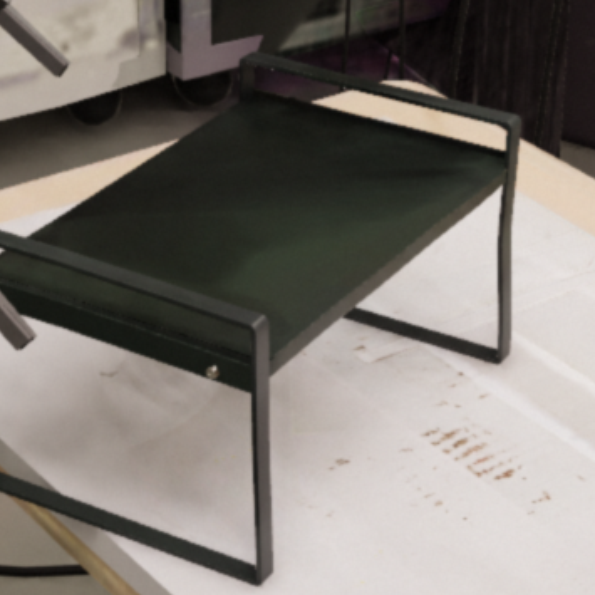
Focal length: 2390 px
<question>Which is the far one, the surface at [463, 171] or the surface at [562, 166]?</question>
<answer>The surface at [562, 166]</answer>
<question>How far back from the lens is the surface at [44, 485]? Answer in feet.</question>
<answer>5.0 feet</answer>
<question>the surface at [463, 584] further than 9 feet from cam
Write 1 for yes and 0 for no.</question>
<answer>0</answer>
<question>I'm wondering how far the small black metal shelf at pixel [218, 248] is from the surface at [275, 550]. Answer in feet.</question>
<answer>0.6 feet</answer>
